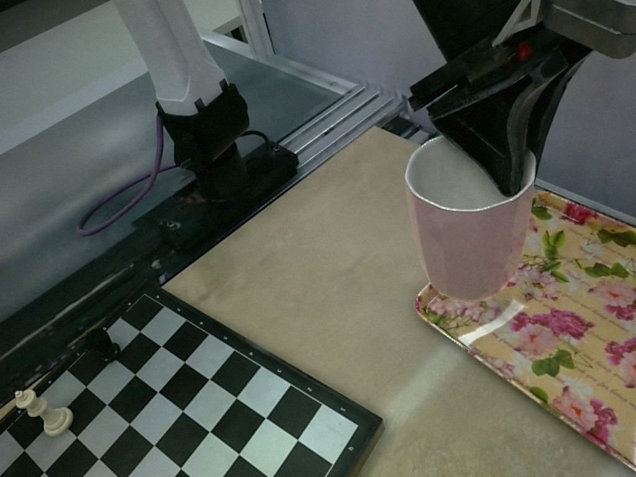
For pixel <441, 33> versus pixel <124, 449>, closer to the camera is pixel <441, 33>.
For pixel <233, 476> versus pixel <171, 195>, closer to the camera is pixel <233, 476>.
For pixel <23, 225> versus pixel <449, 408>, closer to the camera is pixel <449, 408>.
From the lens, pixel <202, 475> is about 400 mm away.
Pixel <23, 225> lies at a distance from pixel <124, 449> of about 430 mm.
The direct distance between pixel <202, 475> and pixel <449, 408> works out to 213 mm.
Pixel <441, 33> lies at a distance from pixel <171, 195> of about 496 mm.
